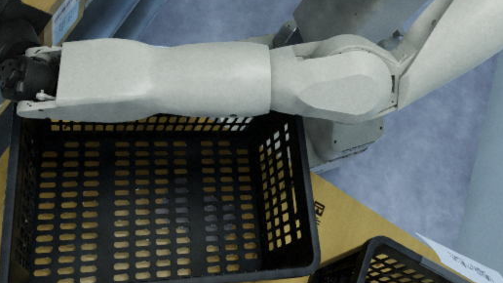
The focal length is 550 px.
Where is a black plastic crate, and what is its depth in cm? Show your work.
Position in the image: (22, 186)
Edge pixels: (4, 202), (315, 212)
Size in the image = √((315 - 4)² + (212 - 202)²) = 311 px
Actual size ≈ 48.1 cm
Distance = focal length · actual size / size in the image = 550 · 48.1 / 311 = 85.1 cm
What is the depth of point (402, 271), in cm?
102.0
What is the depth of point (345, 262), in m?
1.03
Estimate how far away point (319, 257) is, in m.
0.90
